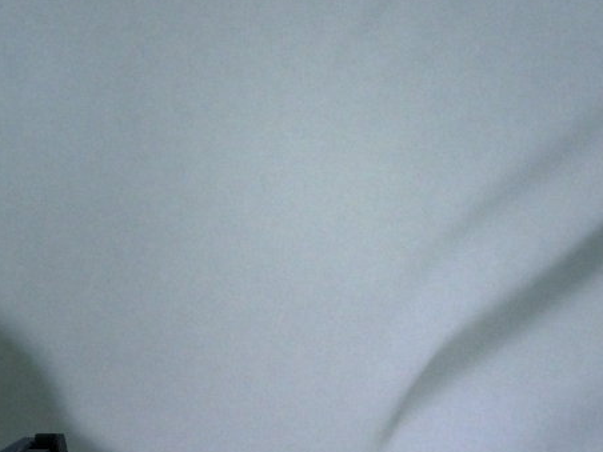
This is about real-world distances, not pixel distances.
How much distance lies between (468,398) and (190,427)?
136mm

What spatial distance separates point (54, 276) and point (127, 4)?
13.1cm

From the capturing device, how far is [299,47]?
1.136 ft

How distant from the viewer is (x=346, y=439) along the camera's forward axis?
0.365 meters

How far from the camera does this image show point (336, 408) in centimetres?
36.5

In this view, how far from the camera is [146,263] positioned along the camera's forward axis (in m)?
0.373

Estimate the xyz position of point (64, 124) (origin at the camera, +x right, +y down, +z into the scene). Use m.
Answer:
(-0.108, -0.046, 0.369)

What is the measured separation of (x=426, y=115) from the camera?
339mm

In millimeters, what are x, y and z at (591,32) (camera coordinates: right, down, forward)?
(117, -78, 317)

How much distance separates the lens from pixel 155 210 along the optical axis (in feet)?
1.207

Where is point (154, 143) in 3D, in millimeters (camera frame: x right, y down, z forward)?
(-67, -37, 363)

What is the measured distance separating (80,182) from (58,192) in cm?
1.3

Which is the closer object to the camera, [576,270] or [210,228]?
[576,270]

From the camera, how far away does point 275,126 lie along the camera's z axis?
35.3 cm

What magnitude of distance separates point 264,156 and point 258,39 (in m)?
0.051

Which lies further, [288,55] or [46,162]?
[46,162]

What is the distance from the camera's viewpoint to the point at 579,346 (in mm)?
334

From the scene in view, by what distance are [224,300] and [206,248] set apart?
26 millimetres

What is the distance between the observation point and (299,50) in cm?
34.6

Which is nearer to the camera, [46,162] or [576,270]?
[576,270]

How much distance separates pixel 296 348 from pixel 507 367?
0.317 ft
